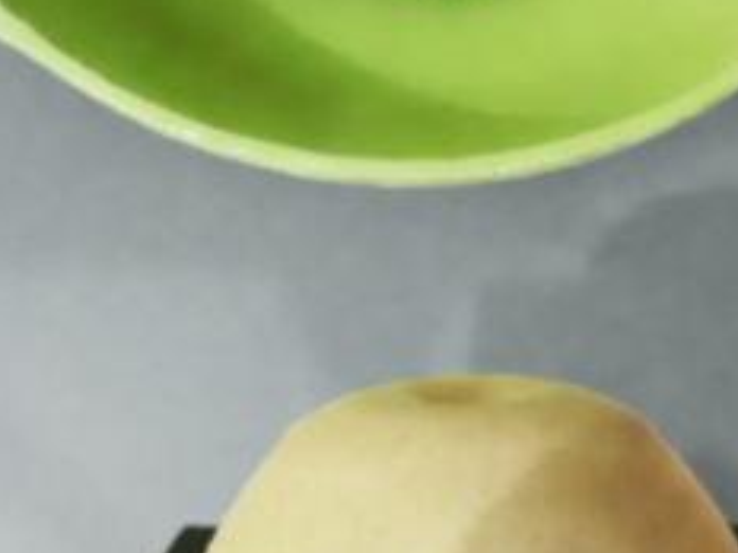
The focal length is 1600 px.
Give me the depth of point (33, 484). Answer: ~337 mm
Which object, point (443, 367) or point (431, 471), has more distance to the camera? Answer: point (443, 367)
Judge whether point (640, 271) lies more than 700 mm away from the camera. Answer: no
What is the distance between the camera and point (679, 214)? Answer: ~328 mm
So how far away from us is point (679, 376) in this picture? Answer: ~328 mm
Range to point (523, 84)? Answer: ~302 mm
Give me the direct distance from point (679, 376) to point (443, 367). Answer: ~49 mm
